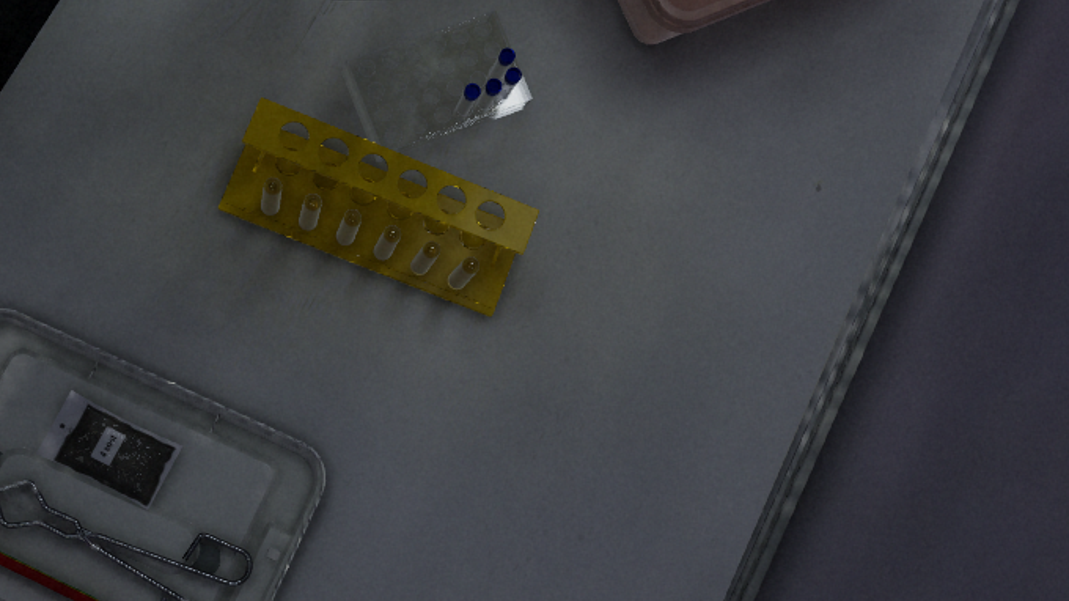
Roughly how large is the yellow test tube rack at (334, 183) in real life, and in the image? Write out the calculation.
Real size ~ 23.5 cm
Edges: (242, 154), (512, 263)
Size in the image = sqrt((512 - 242)**2 + (263 - 154)**2) = 291 px
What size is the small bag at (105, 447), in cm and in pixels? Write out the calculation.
Real size ~ 9.3 cm
Edges: (53, 421), (164, 478)
Size in the image = sqrt((164 - 53)**2 + (478 - 421)**2) = 125 px
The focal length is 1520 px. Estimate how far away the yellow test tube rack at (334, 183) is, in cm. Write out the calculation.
Distance from the camera = focal length * real size / size in the image = 1520 * 23.5 / 291 = 122.7 cm
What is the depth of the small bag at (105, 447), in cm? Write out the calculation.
Distance from the camera = focal length * real size / size in the image = 1520 * 9.3 / 125 = 113.1 cm
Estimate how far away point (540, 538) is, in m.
1.206
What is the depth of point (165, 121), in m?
1.220
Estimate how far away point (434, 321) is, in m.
1.227
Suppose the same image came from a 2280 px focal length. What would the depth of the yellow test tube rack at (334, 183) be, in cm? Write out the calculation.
Distance from the camera = focal length * real size / size in the image = 2280 * 23.5 / 291 = 184.1 cm
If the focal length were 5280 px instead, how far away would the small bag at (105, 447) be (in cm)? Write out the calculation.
Distance from the camera = focal length * real size / size in the image = 5280 * 9.3 / 125 = 392.8 cm
